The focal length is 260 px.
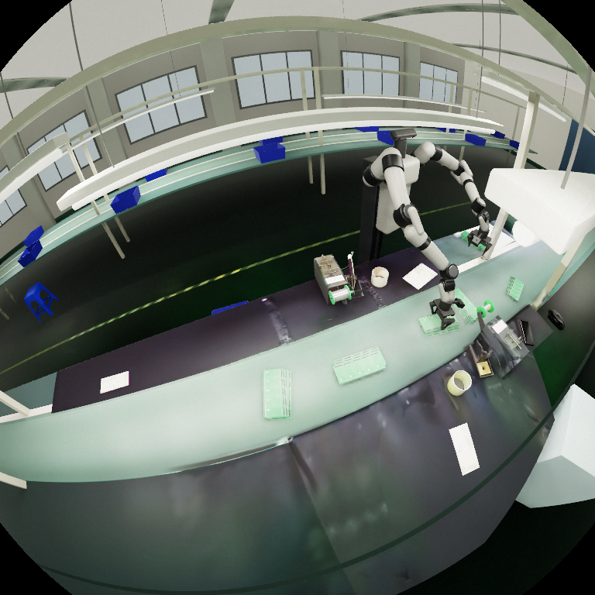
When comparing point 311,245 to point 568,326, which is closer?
point 568,326

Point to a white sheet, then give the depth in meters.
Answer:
(419, 280), 1.220 meters

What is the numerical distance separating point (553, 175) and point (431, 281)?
1.121 metres

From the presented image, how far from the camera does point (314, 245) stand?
105.58 inches

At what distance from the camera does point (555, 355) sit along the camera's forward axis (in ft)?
2.653

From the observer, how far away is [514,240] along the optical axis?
1397mm

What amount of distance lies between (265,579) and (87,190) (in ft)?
3.992

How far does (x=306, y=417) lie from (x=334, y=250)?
78.64 inches

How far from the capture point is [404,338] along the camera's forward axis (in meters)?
1.023

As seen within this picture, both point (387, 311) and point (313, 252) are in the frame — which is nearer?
point (387, 311)

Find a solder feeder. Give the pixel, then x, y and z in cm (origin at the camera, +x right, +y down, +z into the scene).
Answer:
[496,328], at (80.7, 12.4, 81.7)

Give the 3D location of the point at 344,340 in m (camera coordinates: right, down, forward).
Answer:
(0.195, 0.179, 1.049)

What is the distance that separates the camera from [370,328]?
1073 mm

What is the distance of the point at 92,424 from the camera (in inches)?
32.44

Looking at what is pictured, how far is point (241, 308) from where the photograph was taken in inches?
47.47

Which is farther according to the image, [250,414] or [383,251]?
[383,251]

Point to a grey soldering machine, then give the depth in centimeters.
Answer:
(330, 281), 109.9 centimeters

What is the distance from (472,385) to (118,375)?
157.6cm

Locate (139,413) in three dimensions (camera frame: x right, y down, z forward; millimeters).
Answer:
(-676, 494, 875)

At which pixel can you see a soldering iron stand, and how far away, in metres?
[479,357], 0.862 metres

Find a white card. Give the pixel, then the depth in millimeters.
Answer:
(465, 462), 637 millimeters

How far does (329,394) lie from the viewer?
899 mm
